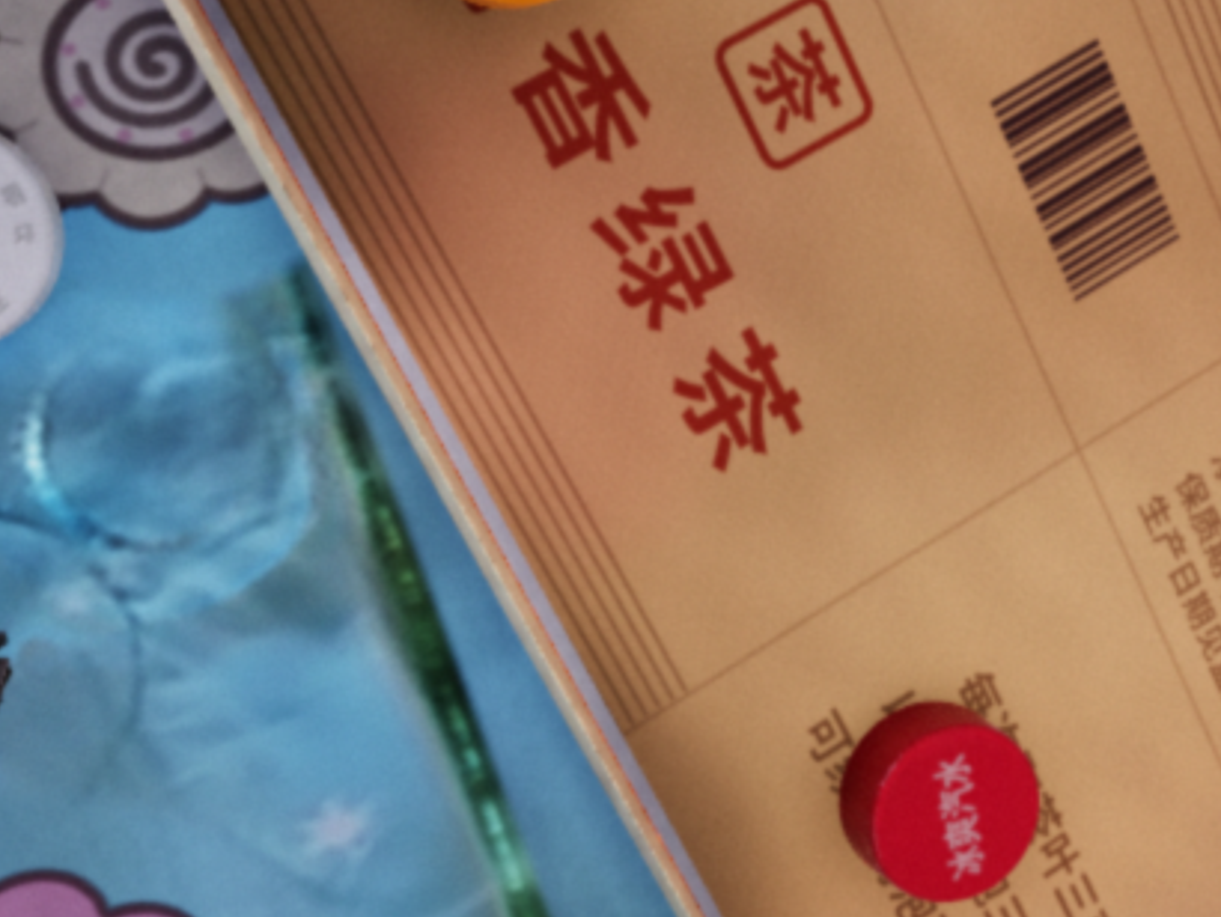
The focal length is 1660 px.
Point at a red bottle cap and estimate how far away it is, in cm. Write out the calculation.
Location: (912, 808)
Edges: (869, 732), (1009, 871)
Apparent span = √((1009 - 869)² + (871 - 732)²) = 197 px
True span ≈ 3.2 cm
Depth = focal length × true span / apparent span = 1660 × 3.2 / 197 = 27.0 cm
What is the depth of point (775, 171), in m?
0.251
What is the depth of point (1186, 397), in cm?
27.7
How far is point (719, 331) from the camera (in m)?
0.251
